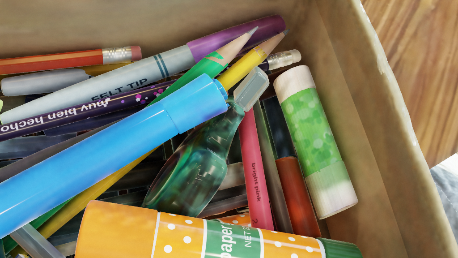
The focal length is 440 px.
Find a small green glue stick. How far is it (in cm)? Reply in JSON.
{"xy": [320, 138], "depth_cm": 20.2}
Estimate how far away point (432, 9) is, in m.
0.307
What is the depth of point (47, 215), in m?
0.183
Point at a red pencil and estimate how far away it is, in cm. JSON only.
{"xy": [115, 53], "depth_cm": 21.1}
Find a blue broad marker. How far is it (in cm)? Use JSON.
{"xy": [42, 188], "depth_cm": 15.9}
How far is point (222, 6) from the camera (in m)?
0.205
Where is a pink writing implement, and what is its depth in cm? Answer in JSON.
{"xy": [259, 188], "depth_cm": 19.3}
